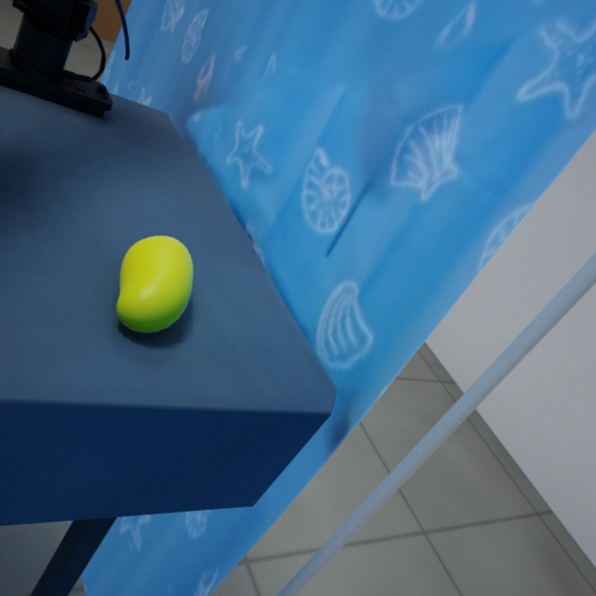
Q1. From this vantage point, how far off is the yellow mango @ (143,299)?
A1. 50.1 cm

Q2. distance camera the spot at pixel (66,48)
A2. 76.8 cm

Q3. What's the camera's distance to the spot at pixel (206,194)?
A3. 82.5 cm

